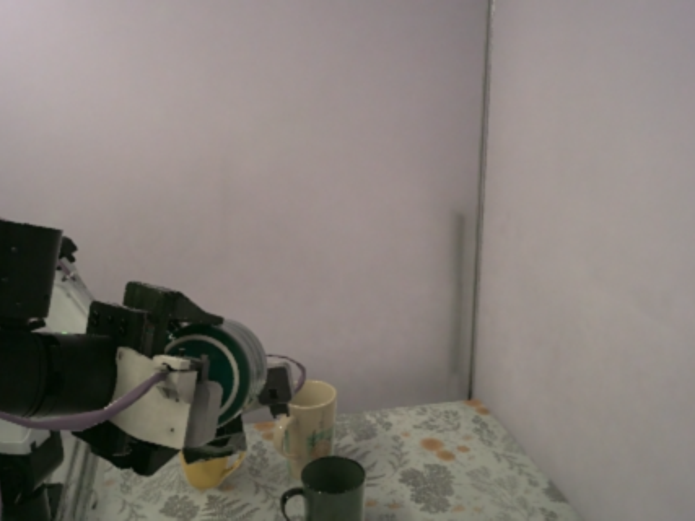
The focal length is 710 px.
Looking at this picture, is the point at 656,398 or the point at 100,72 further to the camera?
the point at 100,72

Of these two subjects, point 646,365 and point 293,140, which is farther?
point 293,140

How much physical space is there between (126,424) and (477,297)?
96.2cm

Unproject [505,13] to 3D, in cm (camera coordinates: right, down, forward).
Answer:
(25.7, -40.2, 115.9)

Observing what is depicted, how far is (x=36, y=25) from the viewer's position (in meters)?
1.05

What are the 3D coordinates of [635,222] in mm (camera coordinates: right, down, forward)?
(350, -46, 867)

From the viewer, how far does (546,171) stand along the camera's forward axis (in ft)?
3.51

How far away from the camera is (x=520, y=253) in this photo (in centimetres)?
117.1

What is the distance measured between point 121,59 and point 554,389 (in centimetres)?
84.2

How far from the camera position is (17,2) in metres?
1.04

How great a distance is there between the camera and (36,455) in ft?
2.97

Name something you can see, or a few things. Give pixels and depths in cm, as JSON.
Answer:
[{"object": "grey-green cup", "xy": [332, 482], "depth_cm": 104.6}]

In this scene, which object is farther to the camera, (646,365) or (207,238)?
(207,238)

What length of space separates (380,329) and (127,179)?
0.52m

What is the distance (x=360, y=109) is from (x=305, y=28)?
161 millimetres

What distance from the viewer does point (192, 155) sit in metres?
1.16

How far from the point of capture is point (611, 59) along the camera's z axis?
0.89m

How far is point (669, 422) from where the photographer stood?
0.83 metres
